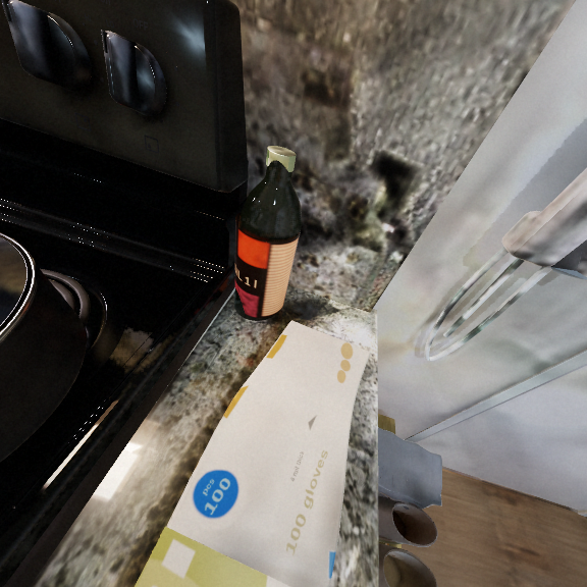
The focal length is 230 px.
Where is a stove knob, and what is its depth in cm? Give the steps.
Position in the image: (43, 33)
Opposite edges: (31, 76), (55, 15)
Size in the image = √((55 − 31)² + (76 − 15)²) = 66 px
True size ≈ 5.3 cm
Distance = focal length × true size ÷ size in the image = 230 × 5.3 ÷ 66 = 18.5 cm
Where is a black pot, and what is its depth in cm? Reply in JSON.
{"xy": [36, 357], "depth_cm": 16.5}
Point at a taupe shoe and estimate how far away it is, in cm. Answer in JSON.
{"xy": [417, 522], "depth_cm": 51.3}
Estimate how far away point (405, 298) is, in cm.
49.0
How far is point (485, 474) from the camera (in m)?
1.043
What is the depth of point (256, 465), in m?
0.218
